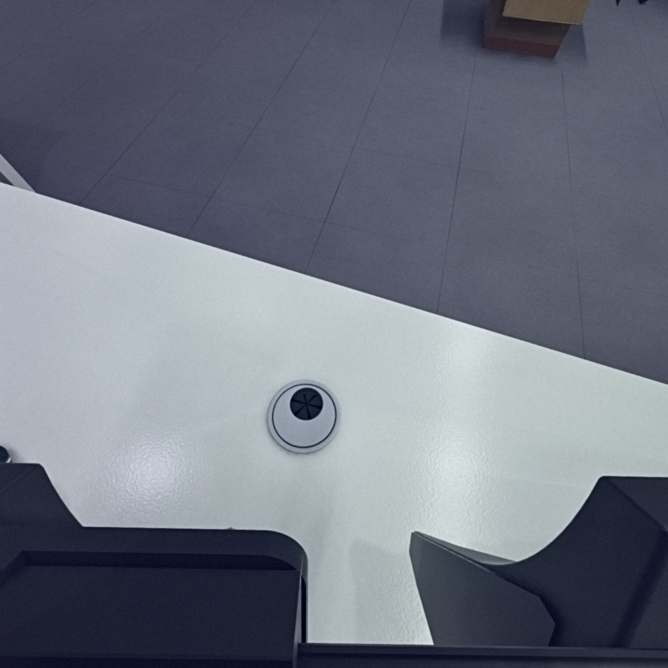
Query: What's the fingertip-to-target distance if the target is the spot at (655, 419)? Reply in plain English.
Result: Estimated at 30.3 centimeters.
Query: Could you tell me how far to the left or right the spot at (164, 430) is from the fingers? Reply in plain English.
Result: I'd say 12.9 centimeters to the left.
Query: What distance lies between the spot at (567, 389) and the tips of the gripper? Reply in plain English.
Result: Something like 25.5 centimeters.
Query: How far forward until the jaws are level with the spot at (164, 430)? Reply in plain English.
Result: 12.0 centimeters ahead.
